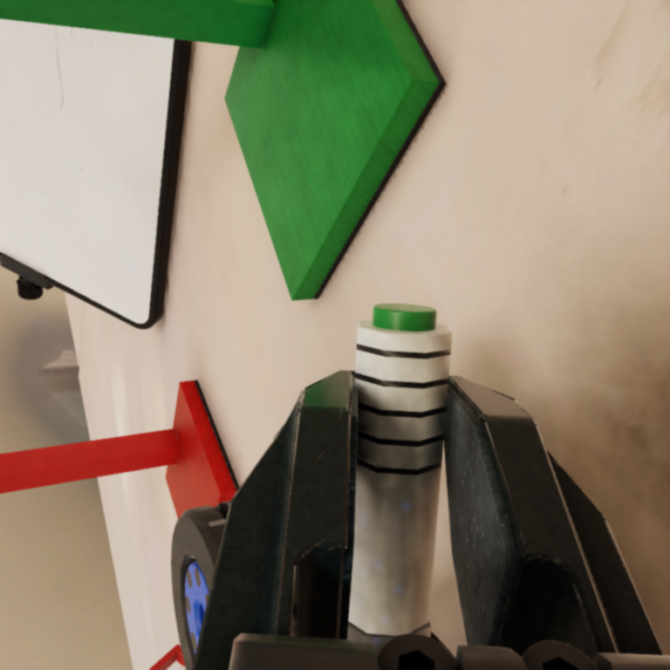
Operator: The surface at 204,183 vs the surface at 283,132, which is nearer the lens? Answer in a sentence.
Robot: Between the surface at 204,183 and the surface at 283,132, the one closer to the camera is the surface at 283,132.
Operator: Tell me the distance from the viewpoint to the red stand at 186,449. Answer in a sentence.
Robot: The z-distance from the camera to the red stand at 186,449 is 14.3 inches.
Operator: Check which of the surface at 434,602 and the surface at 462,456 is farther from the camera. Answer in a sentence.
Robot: Depth comparison of the surface at 434,602 and the surface at 462,456: the farther is the surface at 434,602.
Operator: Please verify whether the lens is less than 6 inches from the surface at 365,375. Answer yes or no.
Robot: Yes
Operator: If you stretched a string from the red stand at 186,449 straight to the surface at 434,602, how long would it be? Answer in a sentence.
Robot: The vector from the red stand at 186,449 to the surface at 434,602 has a length of 8.2 inches.
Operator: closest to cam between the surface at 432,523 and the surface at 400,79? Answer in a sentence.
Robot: Depth-wise, of the surface at 432,523 and the surface at 400,79, the nearer is the surface at 432,523.
